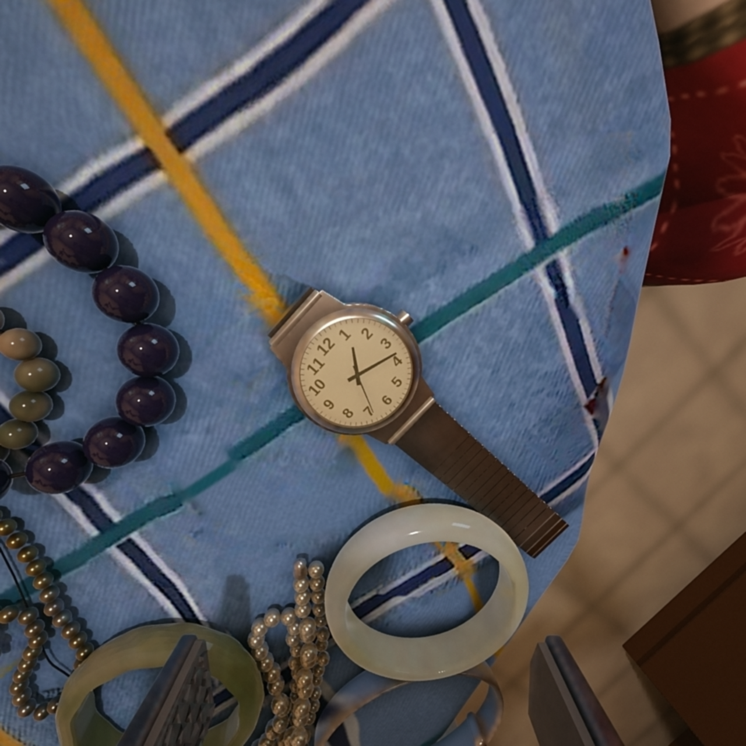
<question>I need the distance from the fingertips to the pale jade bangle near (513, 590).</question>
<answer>about 5.7 cm</answer>
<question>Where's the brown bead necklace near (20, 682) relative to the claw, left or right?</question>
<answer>left</answer>
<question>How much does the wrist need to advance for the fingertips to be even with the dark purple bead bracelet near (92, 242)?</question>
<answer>about 1.5 cm</answer>
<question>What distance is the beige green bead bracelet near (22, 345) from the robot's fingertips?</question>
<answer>about 12.3 cm</answer>
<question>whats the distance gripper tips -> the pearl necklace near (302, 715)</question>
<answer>about 6.3 cm</answer>
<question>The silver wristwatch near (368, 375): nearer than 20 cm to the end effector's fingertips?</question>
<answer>yes</answer>
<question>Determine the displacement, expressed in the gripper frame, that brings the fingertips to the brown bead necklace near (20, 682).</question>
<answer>left 11.5 cm, down 2.7 cm, forward 1.8 cm</answer>
